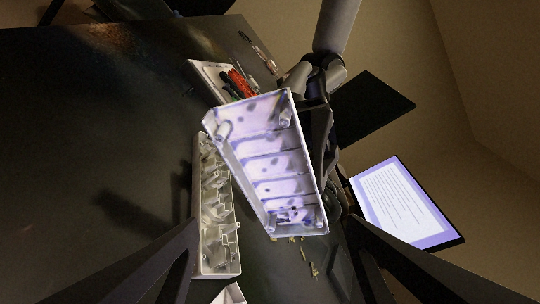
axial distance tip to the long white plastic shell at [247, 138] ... 6.7 centimeters
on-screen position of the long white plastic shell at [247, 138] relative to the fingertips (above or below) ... above
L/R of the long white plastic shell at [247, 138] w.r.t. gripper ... left
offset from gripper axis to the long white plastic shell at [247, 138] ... left 1.7 centimeters; up 2.4 centimeters
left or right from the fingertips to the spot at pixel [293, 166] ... right
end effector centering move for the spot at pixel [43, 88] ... left 21.8 centimeters; up 5.4 centimeters
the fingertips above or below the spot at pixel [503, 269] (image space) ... above
